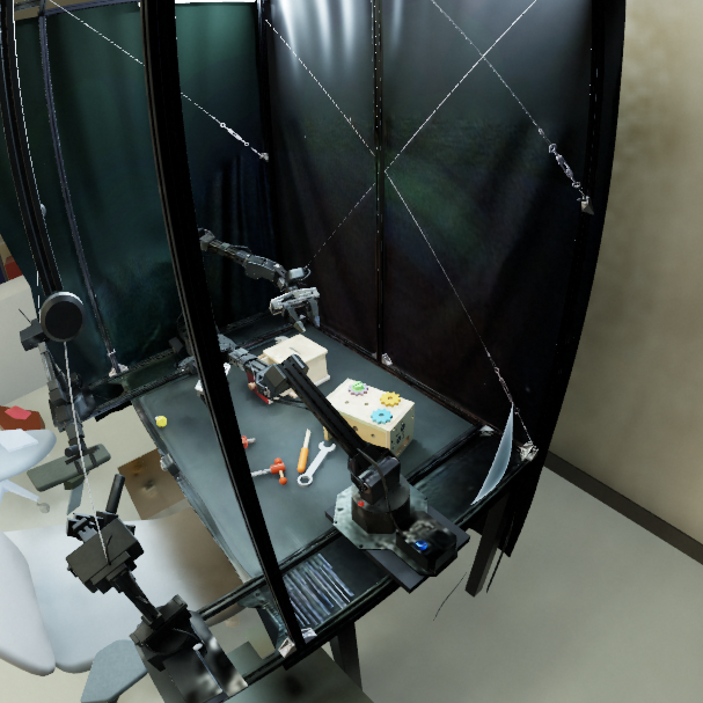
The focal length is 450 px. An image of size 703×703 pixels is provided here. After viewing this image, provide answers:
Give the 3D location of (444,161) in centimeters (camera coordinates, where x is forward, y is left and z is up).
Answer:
(99.8, -21.9, 45.7)

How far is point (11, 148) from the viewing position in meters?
0.285

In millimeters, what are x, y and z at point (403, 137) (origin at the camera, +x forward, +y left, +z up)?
(1062, -130, 552)

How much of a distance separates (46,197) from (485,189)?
1278 millimetres

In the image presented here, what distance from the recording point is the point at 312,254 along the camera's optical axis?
1605 mm

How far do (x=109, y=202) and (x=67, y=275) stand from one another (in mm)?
279

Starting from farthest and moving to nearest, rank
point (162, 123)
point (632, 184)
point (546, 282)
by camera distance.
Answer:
1. point (632, 184)
2. point (546, 282)
3. point (162, 123)

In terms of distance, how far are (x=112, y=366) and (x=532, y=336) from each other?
1392 mm

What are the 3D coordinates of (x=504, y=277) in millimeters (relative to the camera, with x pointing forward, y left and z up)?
(995, -354, 174)

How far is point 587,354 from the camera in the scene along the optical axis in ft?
5.453

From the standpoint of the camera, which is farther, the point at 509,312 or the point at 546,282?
the point at 509,312

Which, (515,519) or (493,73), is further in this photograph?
(515,519)

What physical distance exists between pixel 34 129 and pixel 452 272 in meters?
1.317

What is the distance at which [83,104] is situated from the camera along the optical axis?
106.7 centimetres

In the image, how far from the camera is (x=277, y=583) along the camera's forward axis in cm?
56.8

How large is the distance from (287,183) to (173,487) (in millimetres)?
1296

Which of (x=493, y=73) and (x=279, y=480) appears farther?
(x=279, y=480)

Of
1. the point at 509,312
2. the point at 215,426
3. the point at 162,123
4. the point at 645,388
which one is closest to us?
the point at 162,123

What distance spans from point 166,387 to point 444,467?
0.952m

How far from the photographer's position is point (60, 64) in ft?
3.167

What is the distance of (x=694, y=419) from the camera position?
1.339 meters

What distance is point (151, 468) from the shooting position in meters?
1.816

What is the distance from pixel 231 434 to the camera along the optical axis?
0.417m
